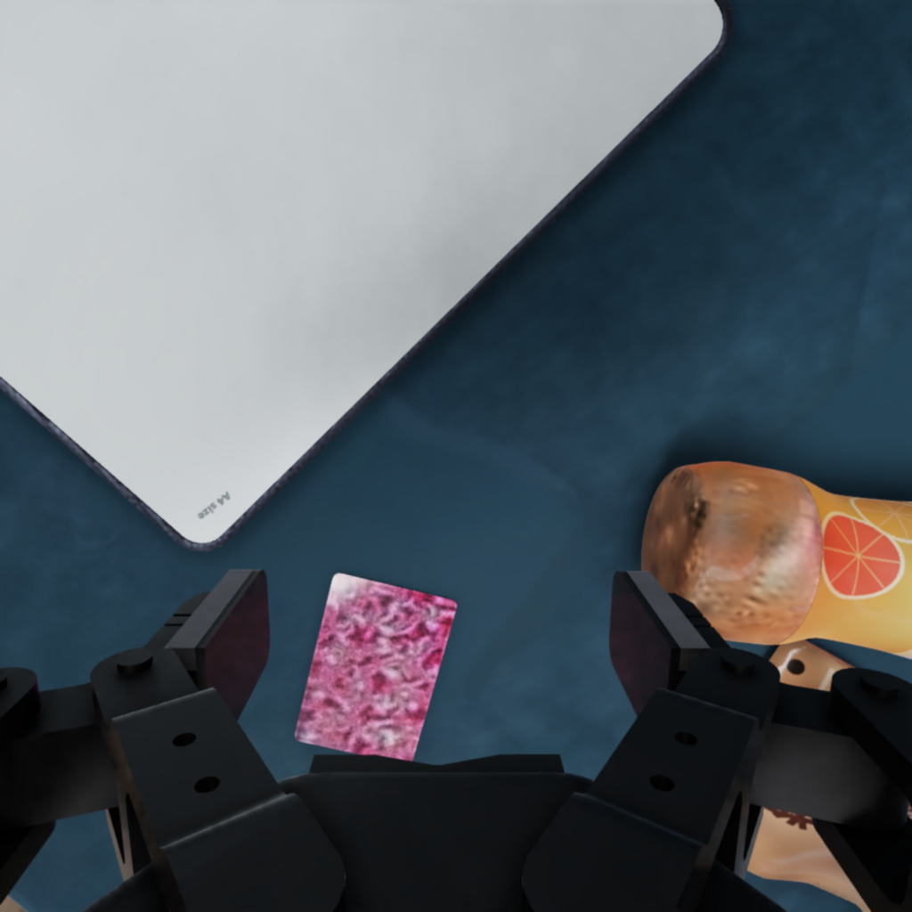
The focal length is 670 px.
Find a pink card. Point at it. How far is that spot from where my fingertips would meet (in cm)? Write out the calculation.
Where the fingertips would meet: pixel (440, 606), depth ≈ 15.0 cm
Pink card: pixel (389, 638), depth ≈ 29.6 cm
Ahead = object depth − fingertip depth = 29.6 − 15.0 = 14.6 cm
Right of the fingertips ≈ -2.6 cm
Down from the fingertips ≈ 4.7 cm
Total distance = √(ahead² + right² + down²) = √(14.6² + (-2.6)² + 4.7²) = 15.6 cm
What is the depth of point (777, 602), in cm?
22.8
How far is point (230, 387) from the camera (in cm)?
26.7
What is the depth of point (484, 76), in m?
0.245
